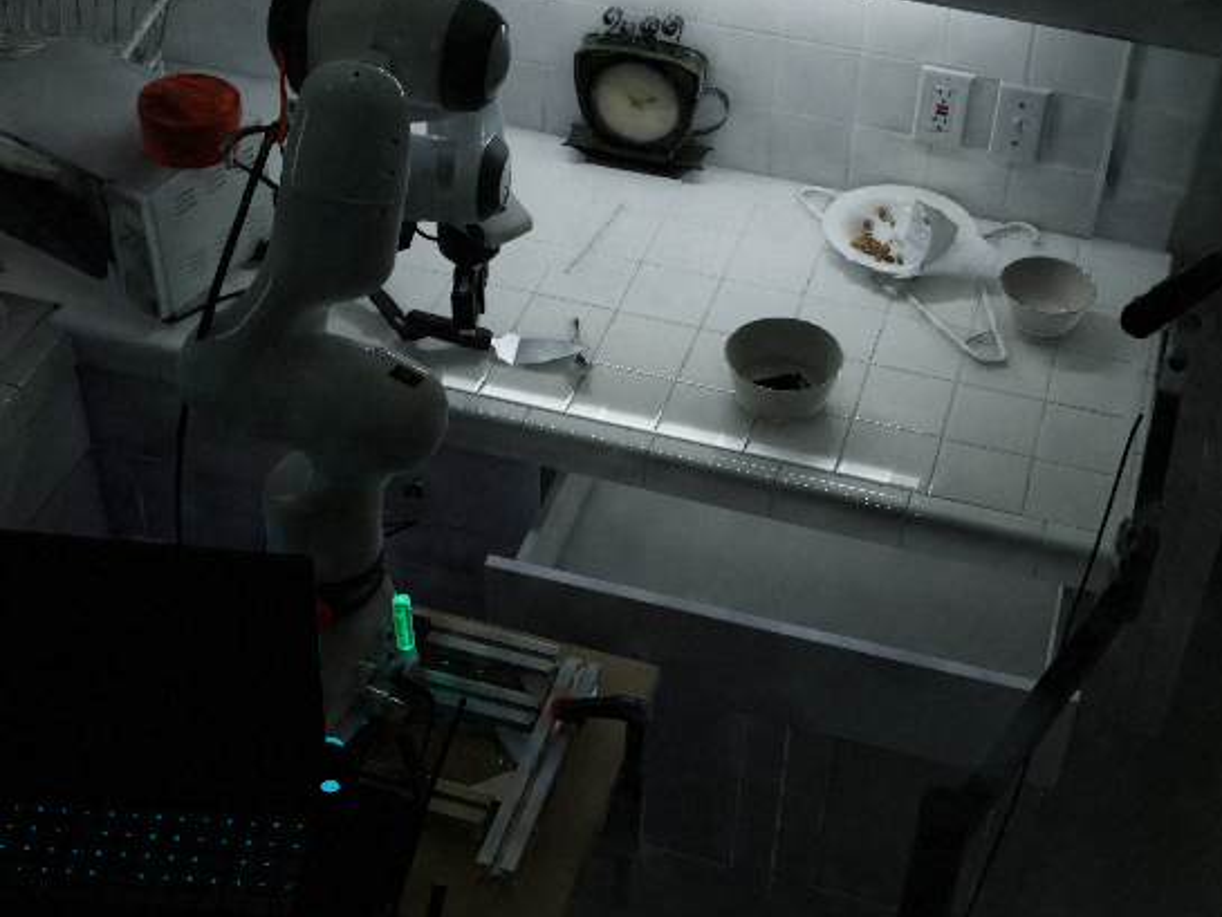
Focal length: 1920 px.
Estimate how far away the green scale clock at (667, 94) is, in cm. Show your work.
True size ≈ 22.1 cm
Edges: (574, 81), (730, 104)
Size in pixels = √((730 - 574)² + (104 - 81)²) = 158 px
Depth = focal length · true size / size in pixels = 1920 · 22.1 / 158 = 268.6 cm
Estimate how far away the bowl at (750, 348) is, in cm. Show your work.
True size ≈ 14.5 cm
Edges: (726, 368), (842, 368)
Size in pixels = 842 - 726 = 116 px
Depth = focal length · true size / size in pixels = 1920 · 14.5 / 116 = 240.0 cm
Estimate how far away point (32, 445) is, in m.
2.363
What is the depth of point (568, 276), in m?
2.510
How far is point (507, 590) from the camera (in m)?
2.190
